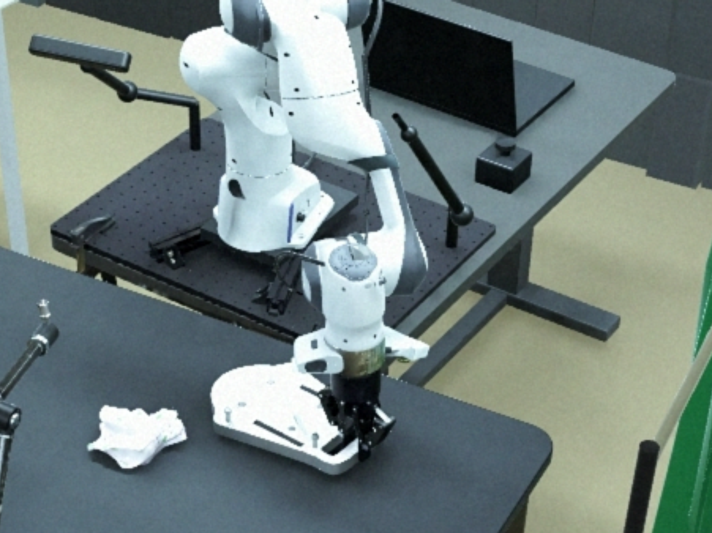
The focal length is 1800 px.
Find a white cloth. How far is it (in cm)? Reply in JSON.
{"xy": [125, 439], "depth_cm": 270.1}
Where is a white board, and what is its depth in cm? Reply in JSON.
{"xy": [267, 393], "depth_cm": 280.4}
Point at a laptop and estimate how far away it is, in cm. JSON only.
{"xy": [439, 51], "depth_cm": 342.7}
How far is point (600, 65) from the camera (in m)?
3.721
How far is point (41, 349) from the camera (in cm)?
257.6
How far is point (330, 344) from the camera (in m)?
2.555
